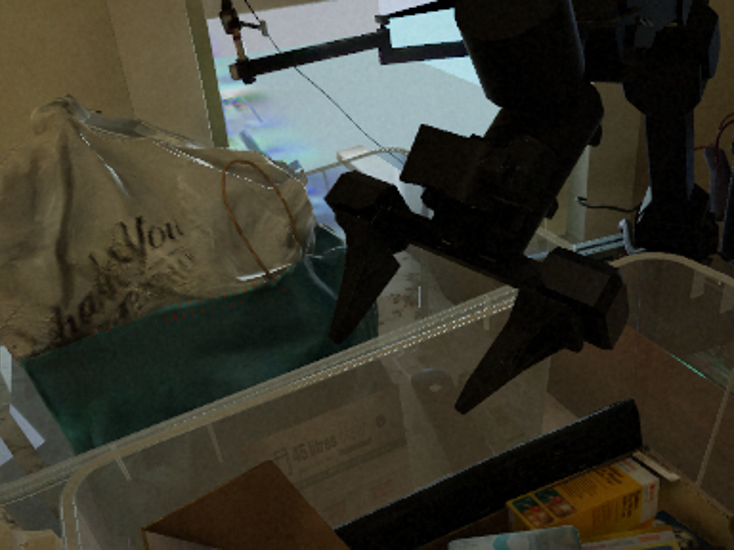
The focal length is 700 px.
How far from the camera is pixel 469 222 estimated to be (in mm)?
399

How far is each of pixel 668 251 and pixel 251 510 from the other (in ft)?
2.08

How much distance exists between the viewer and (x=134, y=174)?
0.64 m

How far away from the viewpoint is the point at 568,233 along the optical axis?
1870mm

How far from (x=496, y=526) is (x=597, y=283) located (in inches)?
13.28

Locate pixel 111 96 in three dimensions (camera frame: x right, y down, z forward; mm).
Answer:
(-488, -342, 1310)

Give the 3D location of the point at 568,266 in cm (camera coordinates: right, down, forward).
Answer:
(10.2, -0.4, 35.7)

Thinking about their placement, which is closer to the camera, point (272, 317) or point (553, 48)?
point (553, 48)

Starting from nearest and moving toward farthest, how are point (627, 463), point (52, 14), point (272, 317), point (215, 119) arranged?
point (272, 317), point (627, 463), point (52, 14), point (215, 119)

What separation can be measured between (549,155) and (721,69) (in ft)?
5.39

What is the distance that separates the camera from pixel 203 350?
601mm

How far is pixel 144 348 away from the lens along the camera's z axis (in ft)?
2.00

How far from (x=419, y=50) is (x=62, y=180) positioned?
61.3 centimetres

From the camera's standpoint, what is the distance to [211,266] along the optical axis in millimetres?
596

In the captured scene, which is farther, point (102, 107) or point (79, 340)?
point (102, 107)

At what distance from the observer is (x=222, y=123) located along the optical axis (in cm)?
144.0

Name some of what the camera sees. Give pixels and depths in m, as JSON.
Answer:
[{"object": "drawstring bag", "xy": [41, 251], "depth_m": 0.598}]

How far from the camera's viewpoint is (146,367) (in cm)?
61.3
